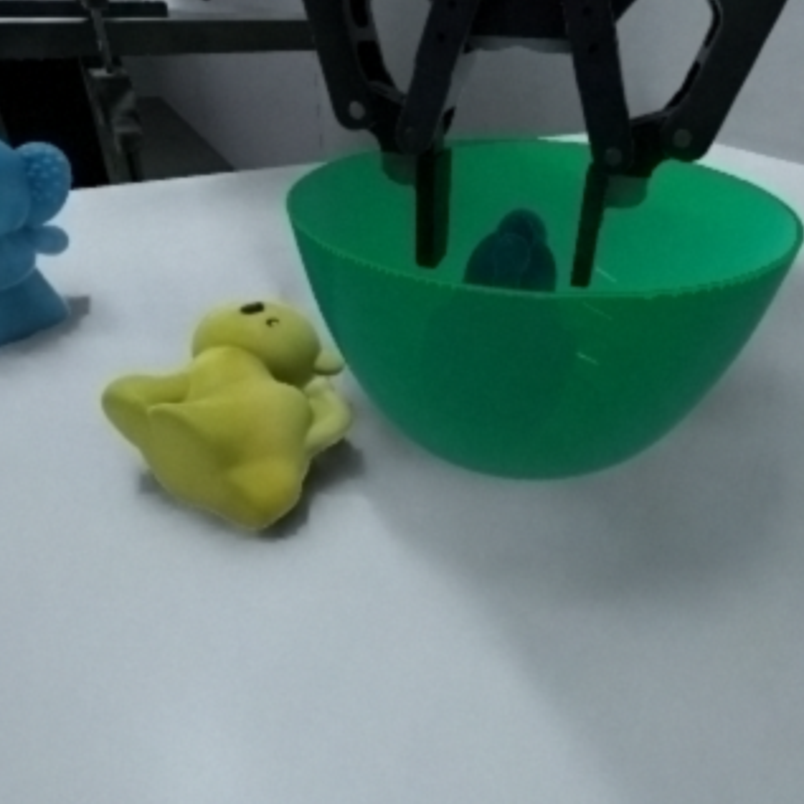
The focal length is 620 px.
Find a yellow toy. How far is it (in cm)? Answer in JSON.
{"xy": [252, 465], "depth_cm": 17.4}
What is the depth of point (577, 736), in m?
0.13
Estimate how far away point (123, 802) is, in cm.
11.9
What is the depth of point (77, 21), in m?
0.47
